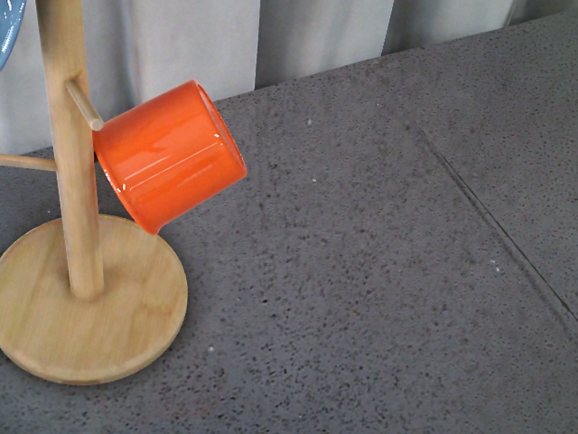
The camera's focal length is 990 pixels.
Q1. is the orange cup at x=195, y=143 nearer to camera compared to the wooden cup tree at x=68, y=307
a) No
b) Yes
A1. b

Q2. How far is pixel x=317, y=107 from where the picture was taken?
a) 797 millimetres
b) 1411 millimetres
A2. a

Q3. How far away from the viewer does pixel x=472, y=75 sit?
a) 3060 millimetres
b) 1603 millimetres
c) 840 millimetres
A3. c

Q4. Let me know the depth of pixel x=162, y=119.
a) 172 millimetres
b) 307 millimetres
c) 978 millimetres
d) 548 millimetres
A4. d

Q5. What's the distance to pixel x=493, y=141 from the camera position?
a) 1133 millimetres
b) 792 millimetres
A5. b

